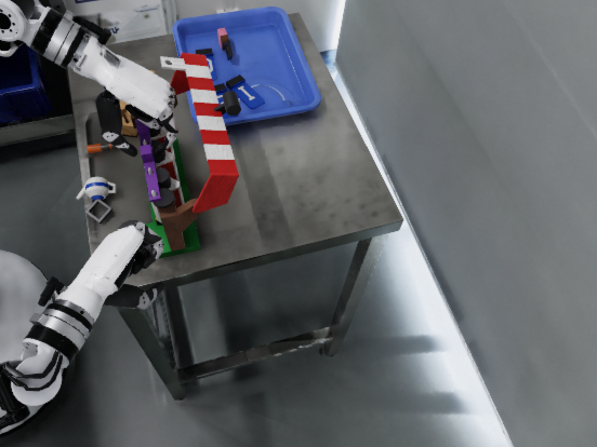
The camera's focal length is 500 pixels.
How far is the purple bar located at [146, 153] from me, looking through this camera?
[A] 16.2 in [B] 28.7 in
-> B
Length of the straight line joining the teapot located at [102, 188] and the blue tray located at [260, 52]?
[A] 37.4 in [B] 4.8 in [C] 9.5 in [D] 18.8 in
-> D
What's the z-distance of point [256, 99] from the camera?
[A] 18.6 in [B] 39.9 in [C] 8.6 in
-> B
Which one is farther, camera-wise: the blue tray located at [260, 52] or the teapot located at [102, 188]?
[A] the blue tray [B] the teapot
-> A
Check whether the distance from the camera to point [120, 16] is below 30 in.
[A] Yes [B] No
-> B
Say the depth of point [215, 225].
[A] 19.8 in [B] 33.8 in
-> B
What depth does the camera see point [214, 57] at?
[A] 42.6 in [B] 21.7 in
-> A
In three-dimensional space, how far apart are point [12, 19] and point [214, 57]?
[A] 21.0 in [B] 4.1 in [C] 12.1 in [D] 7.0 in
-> A
